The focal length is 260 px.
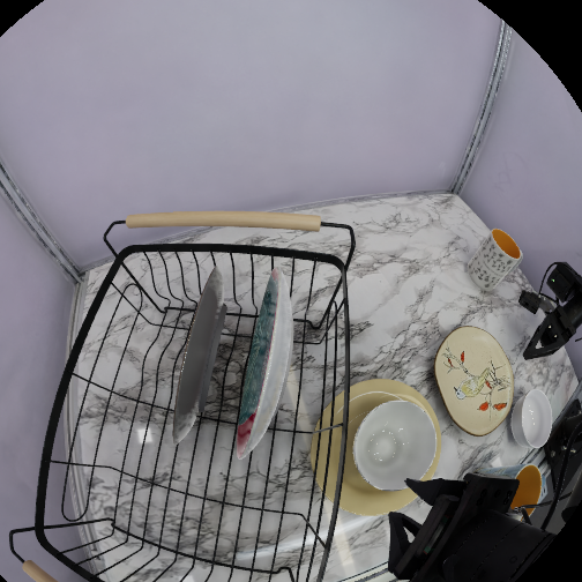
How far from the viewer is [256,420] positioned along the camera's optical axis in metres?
0.172

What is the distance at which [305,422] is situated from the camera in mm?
337

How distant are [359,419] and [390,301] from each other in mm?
223

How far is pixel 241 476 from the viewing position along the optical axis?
0.286 meters

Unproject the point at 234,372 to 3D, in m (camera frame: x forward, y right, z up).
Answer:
(0.375, -0.085, -0.125)

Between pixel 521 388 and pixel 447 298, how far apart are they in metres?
0.261

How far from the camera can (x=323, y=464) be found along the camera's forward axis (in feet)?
0.924

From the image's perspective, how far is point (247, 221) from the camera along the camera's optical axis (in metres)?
0.276

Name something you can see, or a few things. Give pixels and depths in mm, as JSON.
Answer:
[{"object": "black wire dish rack", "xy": [268, 219], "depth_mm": 275}, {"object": "white bowl", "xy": [532, 412], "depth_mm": 313}, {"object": "white mug", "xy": [491, 271], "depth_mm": 442}, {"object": "beige plate", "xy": [476, 353], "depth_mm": 392}, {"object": "gray plate", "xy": [200, 351], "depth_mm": 198}]

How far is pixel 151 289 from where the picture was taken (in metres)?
0.458

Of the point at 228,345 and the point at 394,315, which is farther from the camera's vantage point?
the point at 394,315

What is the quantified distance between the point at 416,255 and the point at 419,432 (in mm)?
376

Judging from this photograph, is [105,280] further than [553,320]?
No

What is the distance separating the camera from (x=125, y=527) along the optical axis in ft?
0.687

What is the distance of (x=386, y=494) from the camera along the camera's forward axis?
0.258 m

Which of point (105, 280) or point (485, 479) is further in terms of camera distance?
point (105, 280)

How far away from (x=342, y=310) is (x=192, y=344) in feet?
1.010

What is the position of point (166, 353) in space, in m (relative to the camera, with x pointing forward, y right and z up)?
(0.385, -0.205, -0.104)
